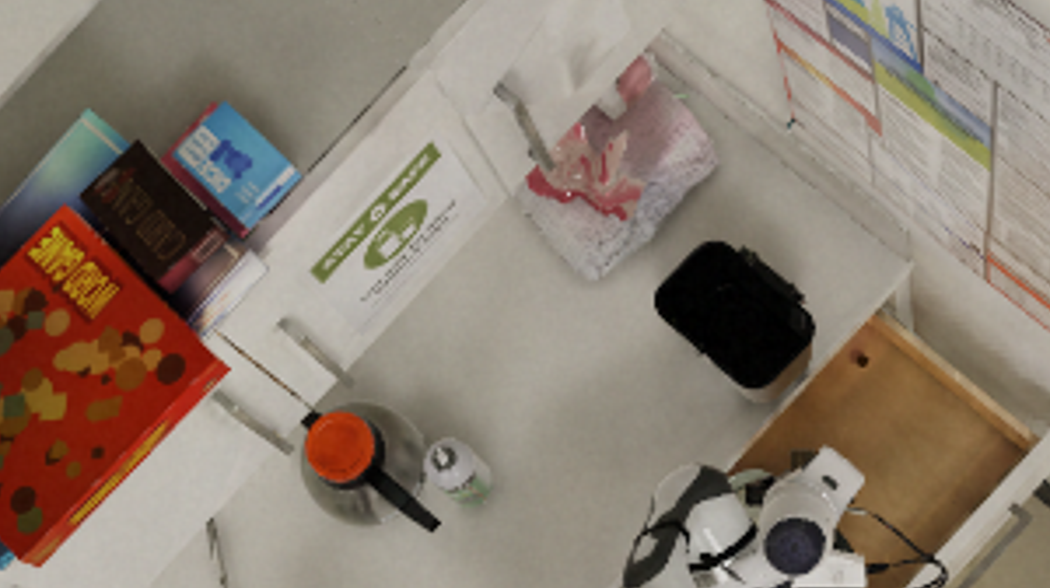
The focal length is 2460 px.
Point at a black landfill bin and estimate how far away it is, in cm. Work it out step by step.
Position in the image: (740, 306)
Endpoints: (680, 262), (803, 370)
Size in pixels = √((803 - 680)² + (370 - 262)²) = 164 px
Actual size ≈ 21.6 cm
Depth = focal length × actual size / size in pixels = 2460 × 21.6 / 164 = 324.0 cm
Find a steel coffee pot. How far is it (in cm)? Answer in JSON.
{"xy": [379, 505], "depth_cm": 325.1}
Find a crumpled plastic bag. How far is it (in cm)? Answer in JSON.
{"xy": [638, 152], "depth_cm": 328.7}
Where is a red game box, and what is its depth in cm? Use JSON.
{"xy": [78, 316], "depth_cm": 237.9}
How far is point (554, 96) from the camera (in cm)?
279.9
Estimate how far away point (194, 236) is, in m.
2.370
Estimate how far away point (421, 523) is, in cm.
323.6
